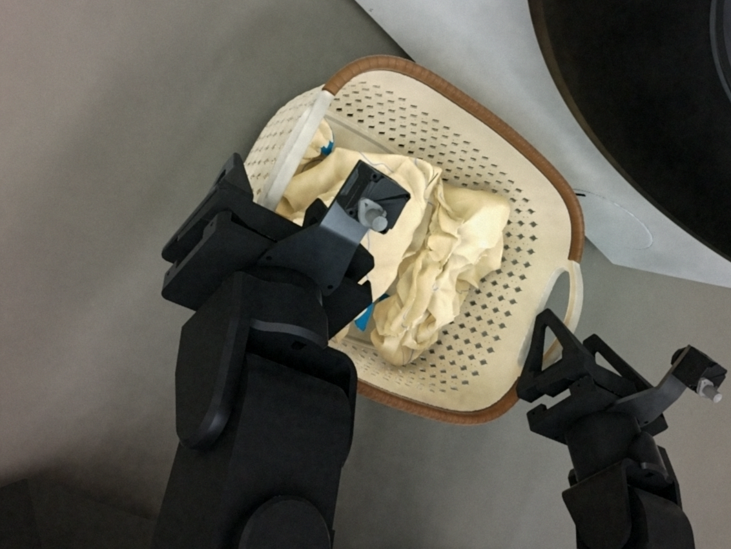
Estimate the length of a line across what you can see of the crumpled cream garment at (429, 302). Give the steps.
True size: about 18.2 cm
Edge pixels: (399, 365), (484, 190)
Size in the image = sqrt((484 - 399)^2 + (365 - 190)^2) = 195 px
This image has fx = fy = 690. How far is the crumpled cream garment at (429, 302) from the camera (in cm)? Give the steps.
Distance = focal length * true size / size in the image = 690 * 18.2 / 195 = 64.4 cm
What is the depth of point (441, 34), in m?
0.567
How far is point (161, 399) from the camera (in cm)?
57.8
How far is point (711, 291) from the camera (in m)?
0.996
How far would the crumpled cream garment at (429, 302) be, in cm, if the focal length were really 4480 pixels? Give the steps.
Distance = focal length * true size / size in the image = 4480 * 18.2 / 195 = 418.1 cm
